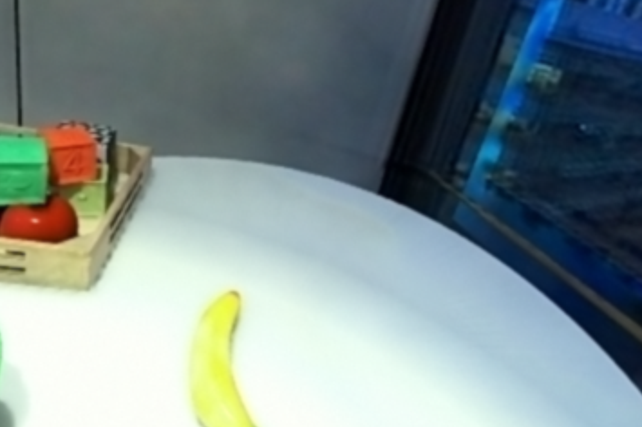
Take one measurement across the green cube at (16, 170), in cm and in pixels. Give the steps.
Real size ≈ 7.3 cm
Endpoints: (16, 137), (16, 204)
Size in the image = 204 - 137 = 67 px
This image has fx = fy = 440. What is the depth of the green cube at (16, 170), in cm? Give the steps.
Depth = focal length · real size / size in the image = 440 · 7.3 / 67 = 47.9 cm
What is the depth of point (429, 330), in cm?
54.2
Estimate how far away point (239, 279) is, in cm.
55.0
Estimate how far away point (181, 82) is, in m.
1.046
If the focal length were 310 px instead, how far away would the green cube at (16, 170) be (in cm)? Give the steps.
Depth = focal length · real size / size in the image = 310 · 7.3 / 67 = 33.8 cm
